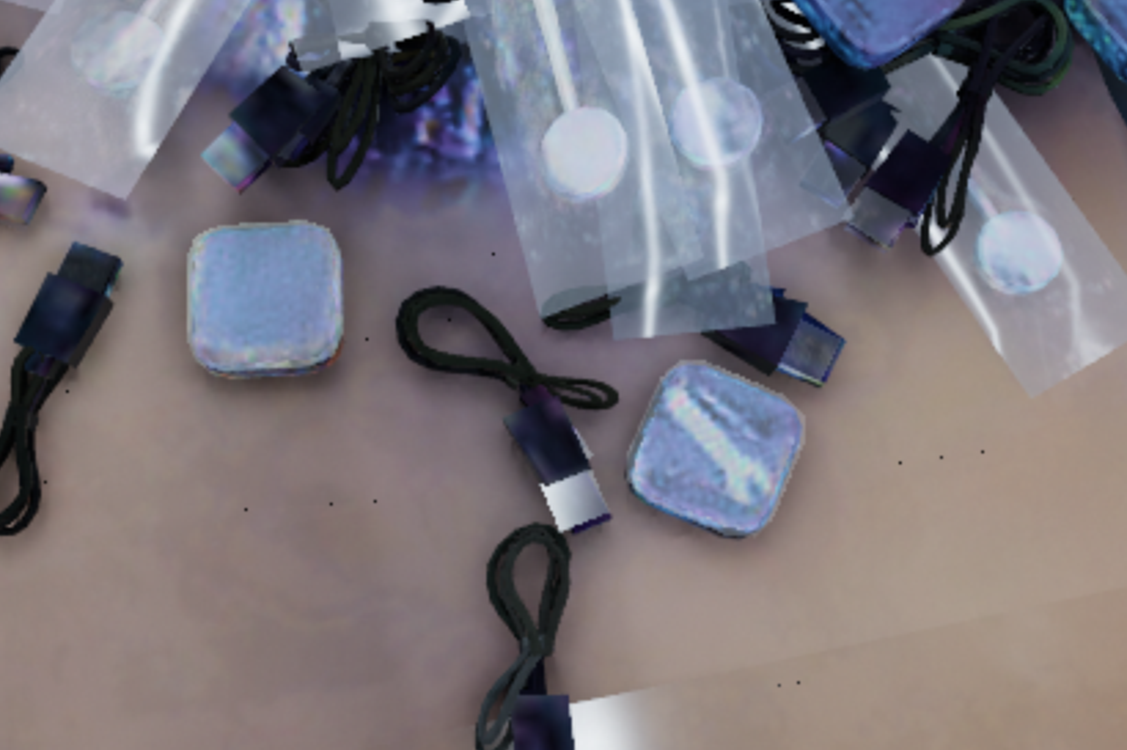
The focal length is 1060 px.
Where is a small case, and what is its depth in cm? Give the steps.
Location: (738, 468)
Edge pixels: (643, 418), (788, 482)
Apparent size = sqrt((788 - 643)**2 + (482 - 418)**2) = 158 px
True size ~ 4.0 cm
Distance = focal length * true size / apparent size = 1060 * 4.0 / 158 = 26.8 cm
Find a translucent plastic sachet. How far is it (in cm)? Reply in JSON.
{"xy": [103, 125], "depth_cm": 24.3}
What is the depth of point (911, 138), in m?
0.27
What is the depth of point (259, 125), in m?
0.26
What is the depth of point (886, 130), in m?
0.28
